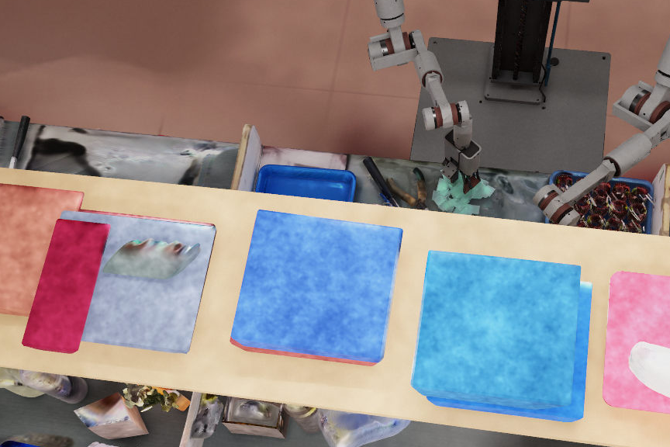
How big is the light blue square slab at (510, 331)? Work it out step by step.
Real span ≈ 24.5 cm
Opposite edges: (418, 322), (576, 339)
Apparent span = √((576 - 418)² + (339 - 322)²) = 159 px
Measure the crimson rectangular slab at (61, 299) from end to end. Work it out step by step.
Real span ≈ 23.1 cm
Opposite edges: (48, 350), (83, 221)
Apparent span = √((83 - 48)² + (350 - 221)²) = 134 px
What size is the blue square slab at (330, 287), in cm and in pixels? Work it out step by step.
Real span ≈ 24.6 cm
Opposite edges: (243, 276), (392, 296)
Apparent span = √((392 - 243)² + (296 - 276)²) = 150 px
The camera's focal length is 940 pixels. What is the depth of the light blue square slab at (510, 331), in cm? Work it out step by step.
Depth = focal length · real span / apparent span = 940 · 24.5 / 159 = 144.8 cm
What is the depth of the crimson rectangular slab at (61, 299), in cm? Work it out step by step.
Depth = focal length · real span / apparent span = 940 · 23.1 / 134 = 162.0 cm
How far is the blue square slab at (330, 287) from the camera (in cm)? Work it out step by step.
Depth = focal length · real span / apparent span = 940 · 24.6 / 150 = 154.2 cm
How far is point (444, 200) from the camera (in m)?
2.299
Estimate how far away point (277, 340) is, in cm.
149.7
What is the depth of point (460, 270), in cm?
150.7
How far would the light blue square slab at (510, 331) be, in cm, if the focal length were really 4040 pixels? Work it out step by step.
Depth = focal length · real span / apparent span = 4040 · 24.5 / 159 = 622.5 cm
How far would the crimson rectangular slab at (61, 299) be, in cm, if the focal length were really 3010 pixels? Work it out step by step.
Depth = focal length · real span / apparent span = 3010 · 23.1 / 134 = 518.9 cm
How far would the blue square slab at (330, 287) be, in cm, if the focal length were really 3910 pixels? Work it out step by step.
Depth = focal length · real span / apparent span = 3910 · 24.6 / 150 = 641.2 cm
